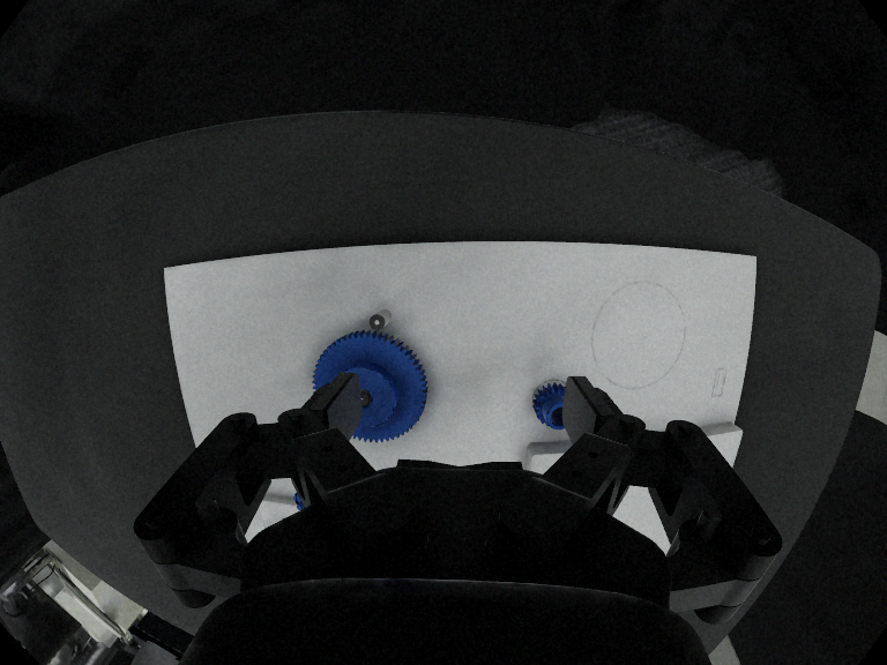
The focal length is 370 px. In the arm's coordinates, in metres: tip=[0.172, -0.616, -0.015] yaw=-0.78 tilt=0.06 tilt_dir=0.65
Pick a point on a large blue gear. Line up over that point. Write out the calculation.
Large blue gear: at (405, 395)
Spot straight below the gripper: (462, 363)
Gap right in the picture ≈ -0.029 m
Gap up in the picture ≈ -0.015 m
Picture right, in the arm's axes = (cos(yaw), sin(yaw)) = (cos(-0.78), sin(-0.78)) = (0.711, -0.703)
Picture up, in the arm's axes = (-sin(yaw), cos(yaw)) = (0.703, 0.711)
Move = gap right × picture right + gap up × picture up = -0.029 × (0.711, -0.703) + (-0.015) × (0.703, 0.711) = (-0.031, 0.010) m
Target = tip + move = (0.172, -0.616) + (-0.031, 0.010) = (0.141, -0.606) m
Distance to move = √((-0.031)² + 0.010²) = 0.033 m
Lined up before moving (within 0.02 m)? 0.033 ≥ 0.02, so no
